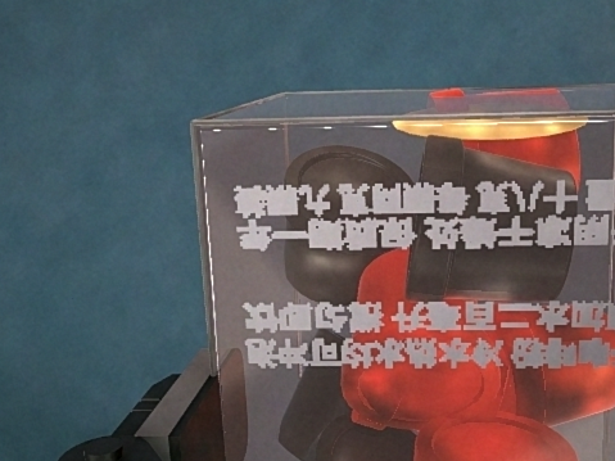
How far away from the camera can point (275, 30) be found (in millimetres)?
309

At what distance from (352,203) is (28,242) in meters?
0.251

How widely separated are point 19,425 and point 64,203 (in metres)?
0.105

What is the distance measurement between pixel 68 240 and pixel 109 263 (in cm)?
1.9

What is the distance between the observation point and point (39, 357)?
1.164 feet

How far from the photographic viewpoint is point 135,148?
1.074 feet

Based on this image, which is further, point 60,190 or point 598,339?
point 60,190

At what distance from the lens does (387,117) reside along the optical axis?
0.394 feet

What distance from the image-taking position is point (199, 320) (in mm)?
341

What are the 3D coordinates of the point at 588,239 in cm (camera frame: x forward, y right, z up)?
(11.9, 4.4, -0.1)

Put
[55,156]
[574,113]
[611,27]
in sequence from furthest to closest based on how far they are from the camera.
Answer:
1. [55,156]
2. [611,27]
3. [574,113]

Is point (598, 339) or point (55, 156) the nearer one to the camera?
point (598, 339)

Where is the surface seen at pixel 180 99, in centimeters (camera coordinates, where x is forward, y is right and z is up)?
(32.0, -5.0, 5.2)

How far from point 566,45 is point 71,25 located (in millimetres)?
193

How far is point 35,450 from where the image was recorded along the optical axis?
0.366m

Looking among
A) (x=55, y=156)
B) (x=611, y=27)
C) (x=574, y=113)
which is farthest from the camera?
(x=55, y=156)

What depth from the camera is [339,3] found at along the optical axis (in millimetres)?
303

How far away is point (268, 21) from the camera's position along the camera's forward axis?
30.8cm

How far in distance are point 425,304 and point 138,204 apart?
226 millimetres

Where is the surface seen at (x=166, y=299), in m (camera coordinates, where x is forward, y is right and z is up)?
(0.341, -0.059, -0.029)

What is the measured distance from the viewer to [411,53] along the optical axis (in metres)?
0.303

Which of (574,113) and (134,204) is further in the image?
(134,204)

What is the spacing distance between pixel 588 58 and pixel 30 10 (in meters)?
0.218
